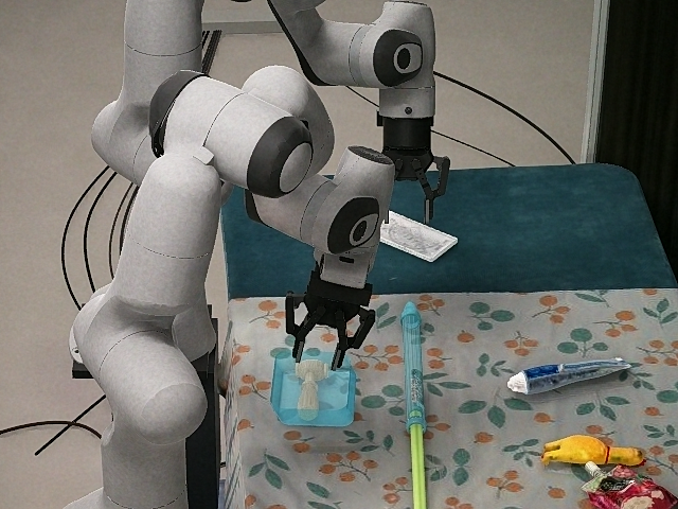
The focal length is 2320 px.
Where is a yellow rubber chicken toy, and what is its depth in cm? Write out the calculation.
Location: (604, 453)
Opposite edges: (543, 450), (638, 450)
Apparent size = 638 − 543 = 95 px
Real size ≈ 13.6 cm
Distance from the camera = focal length × real size / apparent size = 2320 × 13.6 / 95 = 332.1 cm
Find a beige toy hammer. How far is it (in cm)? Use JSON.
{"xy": [307, 370], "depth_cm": 347.6}
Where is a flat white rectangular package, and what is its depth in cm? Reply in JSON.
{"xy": [421, 241], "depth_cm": 379.5}
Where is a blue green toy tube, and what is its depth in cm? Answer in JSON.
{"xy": [415, 386], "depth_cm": 344.3}
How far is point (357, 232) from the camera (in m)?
3.232
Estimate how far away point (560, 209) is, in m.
3.891
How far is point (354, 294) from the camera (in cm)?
330.4
